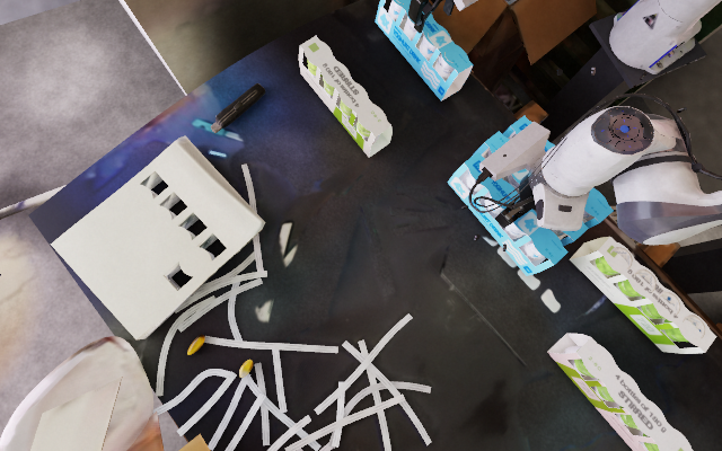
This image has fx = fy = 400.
I want to know how far the blue yoghurt pack at (431, 44) is from the camera. Tell me briefly. 89.3 cm, roughly.
I want to know how far the yoghurt bottle pack at (320, 71) is from the camera. Tell me briefly. 89.4 cm, roughly.
I want to know how far the paper strip at (251, 284) is from the camera. Tell me briefly. 84.8 cm, roughly.
I want to know how far the green yoghurt pack at (642, 423) is from the camera. Tell me briefly. 73.4 cm, roughly.
I want to know how far pixel (575, 442) is from the camera. Tell me briefly. 81.2 cm, roughly.
I want to know how far pixel (320, 410) is from the camera. Tell me briefly. 79.9 cm, roughly.
Estimate how far the yoghurt bottle pack at (320, 71) lies from the blue yoghurt pack at (431, 44) in the physical scene. Tell me briefly. roughly 25.3 cm
